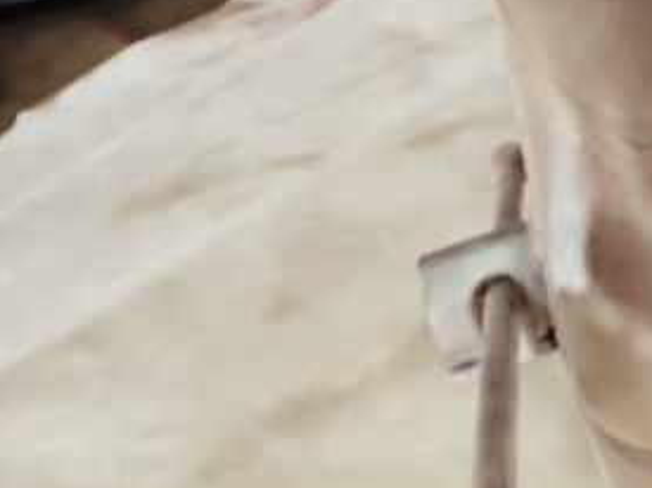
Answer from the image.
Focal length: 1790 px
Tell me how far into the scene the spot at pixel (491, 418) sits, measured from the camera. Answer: 156 millimetres
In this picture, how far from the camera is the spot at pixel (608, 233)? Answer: 151 millimetres
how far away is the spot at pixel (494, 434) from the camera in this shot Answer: 152 millimetres
